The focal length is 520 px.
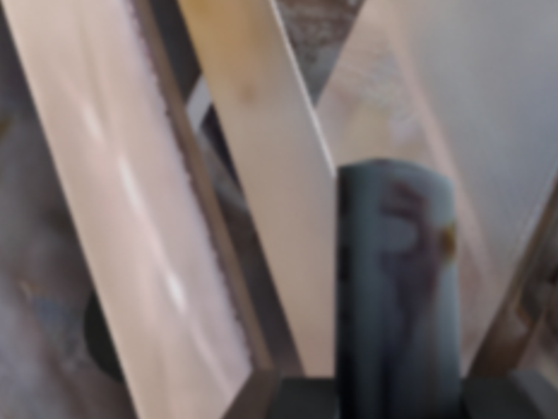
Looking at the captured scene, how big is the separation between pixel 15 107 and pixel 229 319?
0.112 m

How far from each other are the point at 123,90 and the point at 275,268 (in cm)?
7.1

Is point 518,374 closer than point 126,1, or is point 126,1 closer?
point 518,374

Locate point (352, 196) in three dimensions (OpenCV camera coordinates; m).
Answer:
(0.010, -0.002, 0.062)

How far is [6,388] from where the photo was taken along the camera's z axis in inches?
7.82

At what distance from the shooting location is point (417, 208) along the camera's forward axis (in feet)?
0.197

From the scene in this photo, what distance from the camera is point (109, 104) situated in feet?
0.523

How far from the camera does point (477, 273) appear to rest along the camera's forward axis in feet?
0.559

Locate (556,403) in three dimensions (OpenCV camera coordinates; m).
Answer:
(0.033, 0.022, 0.057)

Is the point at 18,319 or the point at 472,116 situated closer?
the point at 472,116

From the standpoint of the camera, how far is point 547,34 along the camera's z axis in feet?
0.542

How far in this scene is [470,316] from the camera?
6.74 inches

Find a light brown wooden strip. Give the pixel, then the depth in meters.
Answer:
(131,109), 0.158 meters

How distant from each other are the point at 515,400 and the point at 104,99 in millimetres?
138

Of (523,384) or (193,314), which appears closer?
(523,384)

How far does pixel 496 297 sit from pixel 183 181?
110mm

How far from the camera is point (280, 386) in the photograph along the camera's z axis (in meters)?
0.068

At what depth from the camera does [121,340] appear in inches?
6.26
